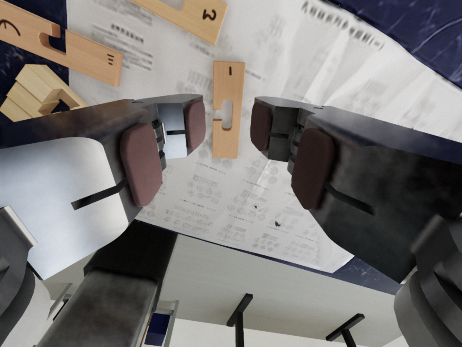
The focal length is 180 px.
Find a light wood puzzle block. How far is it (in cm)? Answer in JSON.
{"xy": [48, 82], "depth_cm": 15.6}
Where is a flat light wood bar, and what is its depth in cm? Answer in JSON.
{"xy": [32, 27], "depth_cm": 14.4}
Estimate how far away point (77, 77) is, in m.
0.170
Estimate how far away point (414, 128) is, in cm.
19.2
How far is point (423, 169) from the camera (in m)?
0.040
